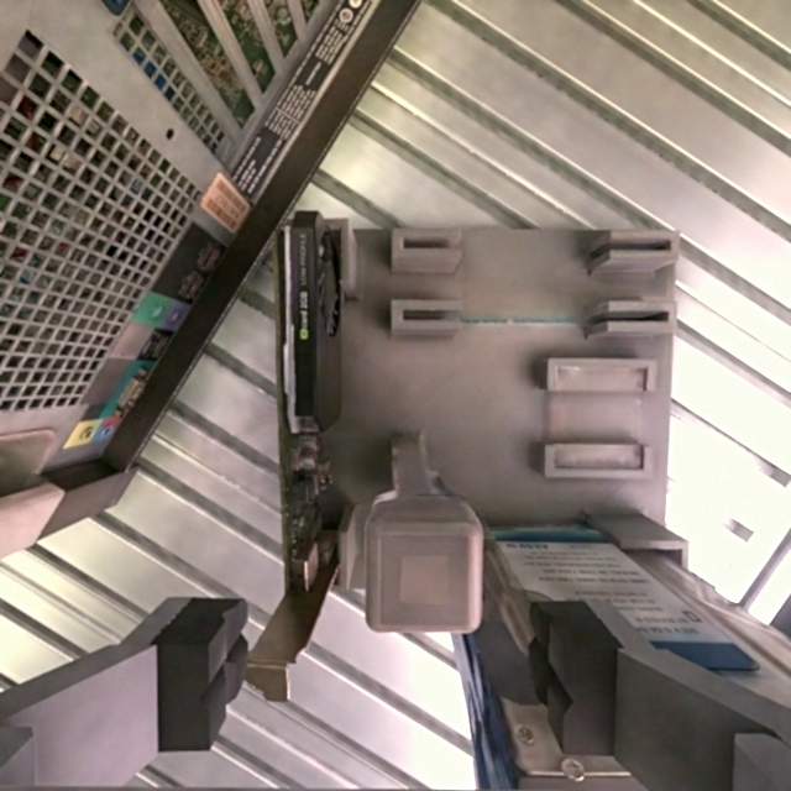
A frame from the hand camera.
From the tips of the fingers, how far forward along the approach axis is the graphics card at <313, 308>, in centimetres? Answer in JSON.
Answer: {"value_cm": 8.1}
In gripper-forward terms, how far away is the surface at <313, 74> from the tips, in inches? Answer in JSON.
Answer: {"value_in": 5.6}
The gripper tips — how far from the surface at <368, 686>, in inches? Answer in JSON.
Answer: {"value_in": 8.9}
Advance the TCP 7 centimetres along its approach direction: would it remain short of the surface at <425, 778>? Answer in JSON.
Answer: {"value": true}
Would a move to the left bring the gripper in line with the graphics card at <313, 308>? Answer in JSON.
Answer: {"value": true}
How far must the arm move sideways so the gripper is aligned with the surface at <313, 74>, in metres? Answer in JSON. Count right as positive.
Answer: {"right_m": -0.042}
